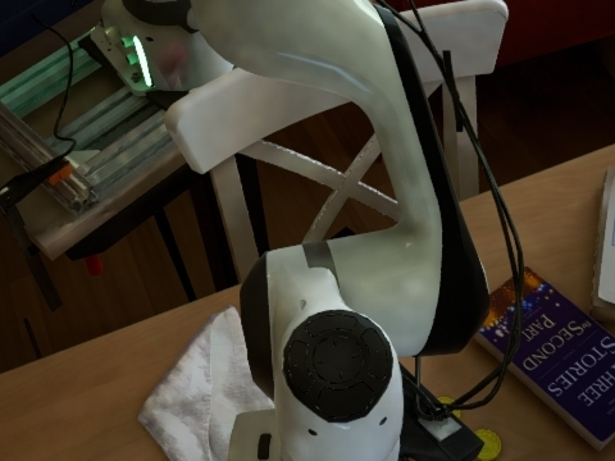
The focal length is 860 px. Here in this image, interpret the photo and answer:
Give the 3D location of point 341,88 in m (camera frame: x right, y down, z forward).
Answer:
(0.023, -0.097, 0.587)

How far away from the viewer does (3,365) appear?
180.8cm

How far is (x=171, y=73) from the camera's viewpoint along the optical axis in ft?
3.705

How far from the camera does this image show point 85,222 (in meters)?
1.090

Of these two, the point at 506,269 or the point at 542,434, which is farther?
the point at 506,269

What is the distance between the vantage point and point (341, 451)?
0.540 meters

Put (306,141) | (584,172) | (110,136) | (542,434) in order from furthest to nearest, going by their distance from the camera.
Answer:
(306,141) → (110,136) → (584,172) → (542,434)

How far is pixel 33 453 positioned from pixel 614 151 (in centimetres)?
77.9

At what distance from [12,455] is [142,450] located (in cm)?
13.9

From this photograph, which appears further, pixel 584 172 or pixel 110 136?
pixel 110 136

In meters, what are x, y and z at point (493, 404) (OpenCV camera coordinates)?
(0.194, 0.181, 0.897)

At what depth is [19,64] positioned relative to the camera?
1.265m

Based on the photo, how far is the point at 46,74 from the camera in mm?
1192

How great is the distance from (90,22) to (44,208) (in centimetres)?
36.0

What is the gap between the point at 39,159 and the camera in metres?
1.100

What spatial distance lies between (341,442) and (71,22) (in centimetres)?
98.2

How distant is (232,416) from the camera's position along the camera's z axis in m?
0.899
